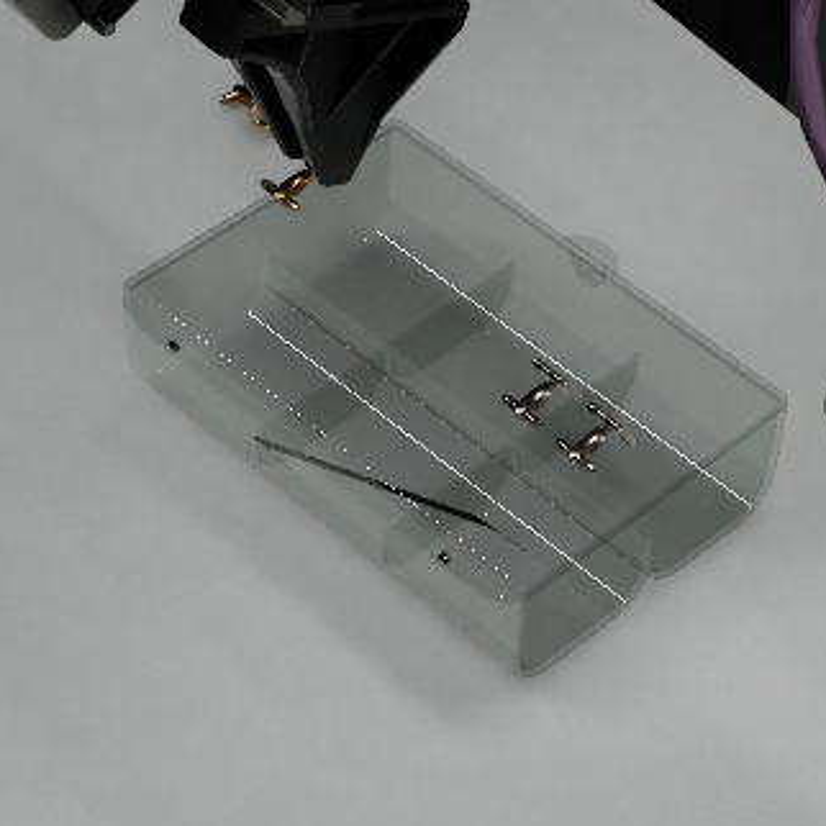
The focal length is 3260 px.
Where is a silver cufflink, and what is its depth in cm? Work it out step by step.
Pixel: (532, 401)
Opposite edges: (518, 418), (561, 374)
Apparent span = sqrt((561 - 518)^2 + (418 - 374)^2) = 62 px
Real span: about 1.9 cm
Depth = focal length * real span / apparent span = 3260 * 1.9 / 62 = 99.9 cm
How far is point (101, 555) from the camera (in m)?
1.030
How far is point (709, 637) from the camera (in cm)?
103.3
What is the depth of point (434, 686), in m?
1.008
